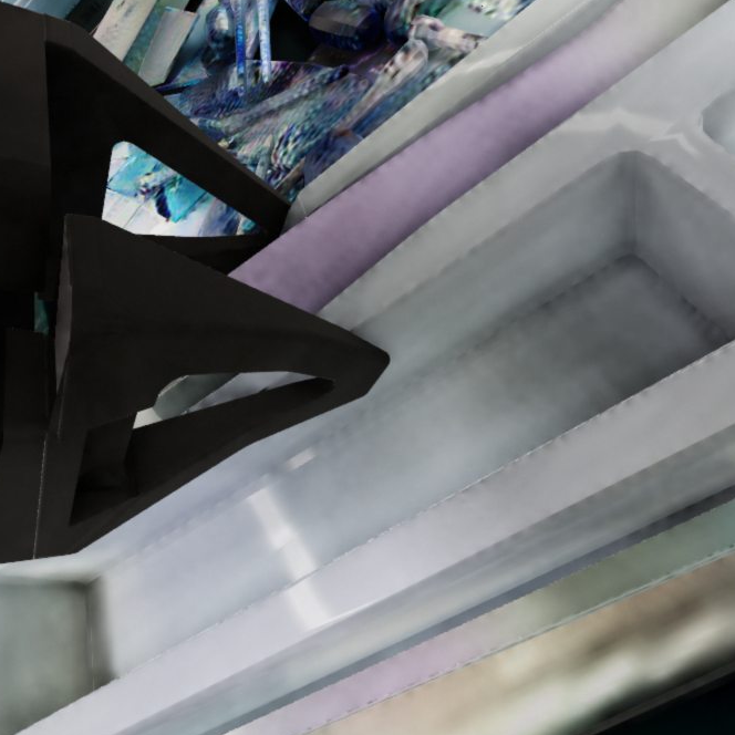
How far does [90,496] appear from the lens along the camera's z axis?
88 mm

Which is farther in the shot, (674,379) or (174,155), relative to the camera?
(174,155)

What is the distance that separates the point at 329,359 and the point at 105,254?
5.2 centimetres

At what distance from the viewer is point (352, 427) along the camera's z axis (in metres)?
0.139

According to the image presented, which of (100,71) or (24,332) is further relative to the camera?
(100,71)

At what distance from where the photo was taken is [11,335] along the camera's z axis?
71 millimetres

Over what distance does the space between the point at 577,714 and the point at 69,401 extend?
0.582ft

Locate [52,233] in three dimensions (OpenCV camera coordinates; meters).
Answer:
(-0.080, -0.034, 0.120)

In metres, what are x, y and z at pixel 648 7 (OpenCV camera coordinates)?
(0.059, -0.077, 0.118)

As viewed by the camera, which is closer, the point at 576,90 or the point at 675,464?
the point at 675,464

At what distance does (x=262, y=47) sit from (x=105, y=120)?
30.9 cm

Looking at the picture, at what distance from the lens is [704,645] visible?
0.162 m

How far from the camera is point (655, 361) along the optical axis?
115 mm

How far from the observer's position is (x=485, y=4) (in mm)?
271

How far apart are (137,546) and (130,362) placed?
11.5cm

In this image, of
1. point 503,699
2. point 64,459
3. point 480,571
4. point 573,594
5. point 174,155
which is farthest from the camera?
point 503,699

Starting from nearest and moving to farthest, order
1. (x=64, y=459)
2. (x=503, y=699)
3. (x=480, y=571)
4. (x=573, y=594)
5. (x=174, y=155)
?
(x=64, y=459) → (x=480, y=571) → (x=174, y=155) → (x=573, y=594) → (x=503, y=699)

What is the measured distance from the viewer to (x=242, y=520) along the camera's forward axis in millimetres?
143

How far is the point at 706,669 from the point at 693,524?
1.86 inches

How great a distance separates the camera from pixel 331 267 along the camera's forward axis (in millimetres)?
125

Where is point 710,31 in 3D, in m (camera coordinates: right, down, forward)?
(0.061, -0.061, 0.102)

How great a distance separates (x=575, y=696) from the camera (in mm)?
168
